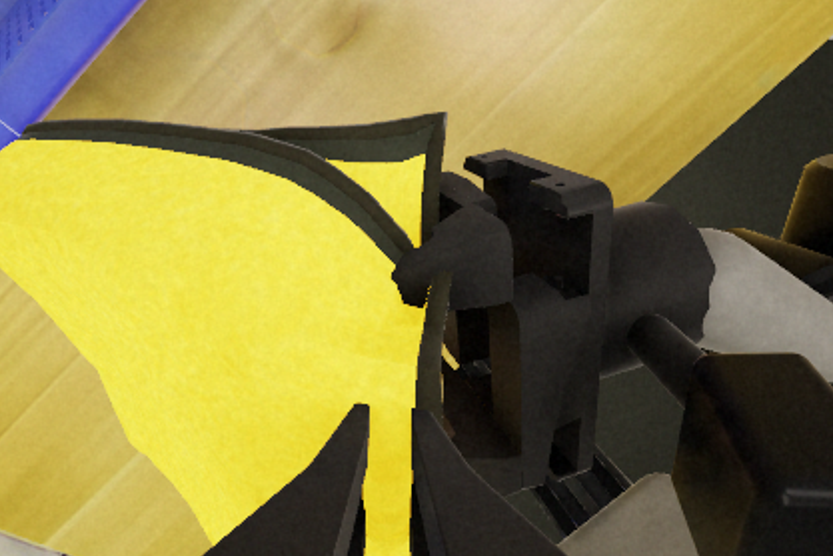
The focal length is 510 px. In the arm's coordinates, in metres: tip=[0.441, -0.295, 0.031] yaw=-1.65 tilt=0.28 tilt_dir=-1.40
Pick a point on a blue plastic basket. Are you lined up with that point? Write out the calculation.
Blue plastic basket: at (0, 87)
Going straight down, the gripper lands at: (368, 369)
Gap right in the image: about -0.109 m
Gap up in the image: about 0.061 m
Image right, in the arm's axes = (cos(yaw), sin(yaw)) = (cos(-1.65), sin(-1.65)) = (-0.079, -0.997)
Image up, in the arm's axes = (-sin(yaw), cos(yaw)) = (0.997, -0.079)
Move = gap right * image right + gap up * image up = -0.109 * (-0.079, -0.997) + 0.061 * (0.997, -0.079) = (0.069, 0.104) m
Target = tip + move = (0.441, -0.295) + (0.069, 0.104) = (0.510, -0.191) m
Distance to move = sqrt(0.069^2 + 0.104^2) = 0.125 m
Lined up (within 0.02 m)? 0.125 >= 0.02, so no
